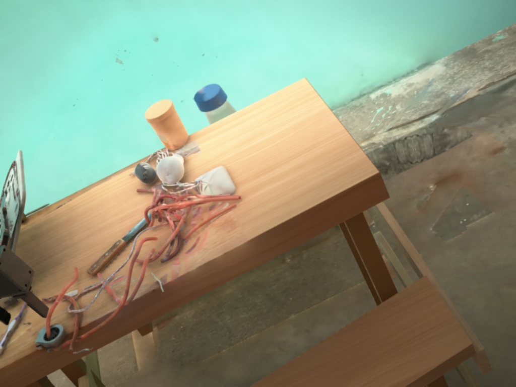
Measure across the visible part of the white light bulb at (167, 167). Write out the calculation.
Actual span: about 5.8 cm
Edge pixels: (156, 167), (183, 167)
Span in the image = 183 - 156 = 27 px
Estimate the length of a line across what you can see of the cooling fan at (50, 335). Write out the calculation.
Actual span: about 6.0 cm
Edge pixels: (37, 348), (62, 325)
Span in the image = sqrt((62 - 37)^2 + (348 - 325)^2) = 34 px
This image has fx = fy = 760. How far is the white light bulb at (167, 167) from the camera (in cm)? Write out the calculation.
Depth = focal length * actual span / span in the image = 760 * 5.8 / 27 = 163.3 cm
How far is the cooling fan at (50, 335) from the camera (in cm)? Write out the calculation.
Depth = focal length * actual span / span in the image = 760 * 6.0 / 34 = 134.1 cm
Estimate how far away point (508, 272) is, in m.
2.060
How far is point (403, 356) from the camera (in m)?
1.490
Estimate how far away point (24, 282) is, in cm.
127.7
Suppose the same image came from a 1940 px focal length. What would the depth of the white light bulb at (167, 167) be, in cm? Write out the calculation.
Depth = focal length * actual span / span in the image = 1940 * 5.8 / 27 = 416.7 cm
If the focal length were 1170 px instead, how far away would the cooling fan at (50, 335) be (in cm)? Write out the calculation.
Depth = focal length * actual span / span in the image = 1170 * 6.0 / 34 = 206.5 cm
